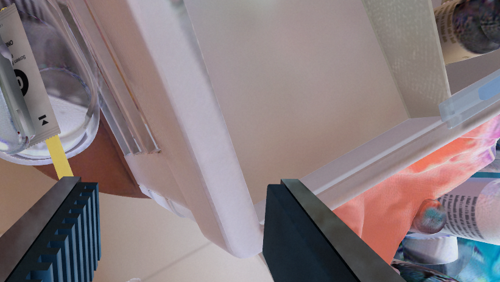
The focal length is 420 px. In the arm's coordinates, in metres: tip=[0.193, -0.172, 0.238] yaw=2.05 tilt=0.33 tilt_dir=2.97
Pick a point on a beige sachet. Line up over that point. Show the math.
Beige sachet: at (16, 40)
Where the gripper would land: (107, 172)
Error right in the image ≈ -0.066 m
Error up in the image ≈ 0.094 m
Image right, in the arm's axes = (cos(yaw), sin(yaw)) = (cos(2.05), sin(2.05)) = (-0.461, 0.887)
Image up, in the arm's axes = (-sin(yaw), cos(yaw)) = (-0.887, -0.461)
Move = error right × image right + error up × image up = -0.066 × (-0.461, 0.887) + 0.094 × (-0.887, -0.461) = (-0.053, -0.102) m
Target = tip + move = (0.193, -0.172) + (-0.053, -0.102) = (0.140, -0.274) m
Distance to move = √((-0.053)² + (-0.102)²) = 0.115 m
Lined up to begin with (within 0.02 m)? 0.115 ≥ 0.02, so no
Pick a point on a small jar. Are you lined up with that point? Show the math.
Small jar: at (427, 221)
Where the gripper would land: (107, 172)
Error right in the image ≈ 0.220 m
Error up in the image ≈ -0.031 m
Image right, in the arm's axes = (cos(yaw), sin(yaw)) = (cos(2.05), sin(2.05)) = (-0.461, 0.887)
Image up, in the arm's axes = (-sin(yaw), cos(yaw)) = (-0.887, -0.461)
Move = error right × image right + error up × image up = 0.220 × (-0.461, 0.887) + (-0.031) × (-0.887, -0.461) = (-0.074, 0.209) m
Target = tip + move = (0.193, -0.172) + (-0.074, 0.209) = (0.119, 0.037) m
Distance to move = √((-0.074)² + 0.209²) = 0.222 m
Lined up (within 0.02 m)? 0.222 ≥ 0.02, so no
